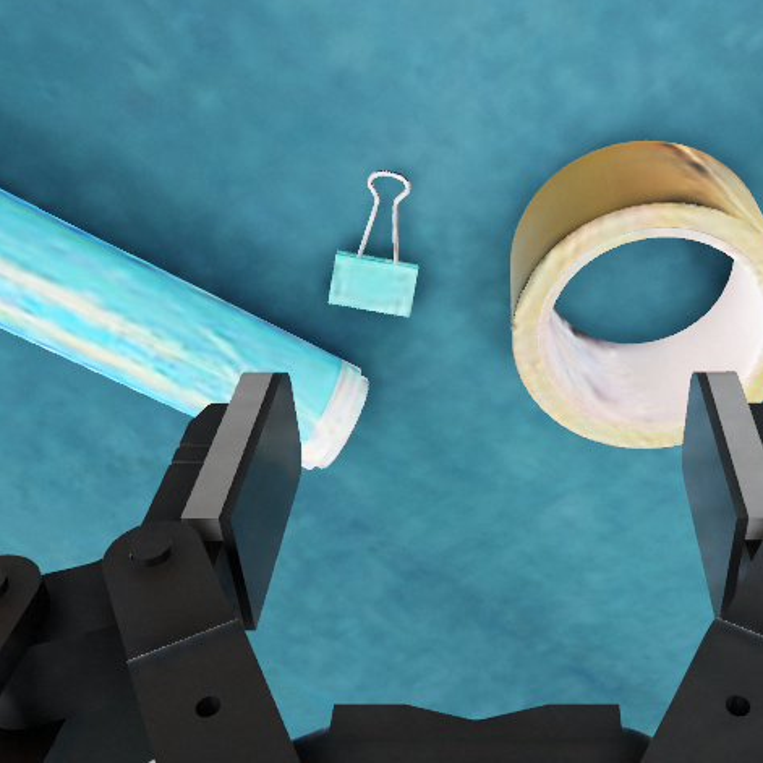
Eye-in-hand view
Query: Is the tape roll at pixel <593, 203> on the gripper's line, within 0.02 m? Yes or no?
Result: no
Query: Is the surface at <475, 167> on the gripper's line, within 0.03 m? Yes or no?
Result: no
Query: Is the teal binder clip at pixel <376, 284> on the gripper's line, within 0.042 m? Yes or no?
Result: no
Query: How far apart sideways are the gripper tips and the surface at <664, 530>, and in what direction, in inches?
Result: right: 3.0
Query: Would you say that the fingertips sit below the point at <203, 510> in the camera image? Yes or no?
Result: no
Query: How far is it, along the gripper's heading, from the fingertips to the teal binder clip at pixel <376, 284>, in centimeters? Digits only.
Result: 20.0
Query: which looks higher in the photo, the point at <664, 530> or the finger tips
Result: the finger tips
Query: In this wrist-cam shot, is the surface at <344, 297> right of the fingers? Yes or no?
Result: no
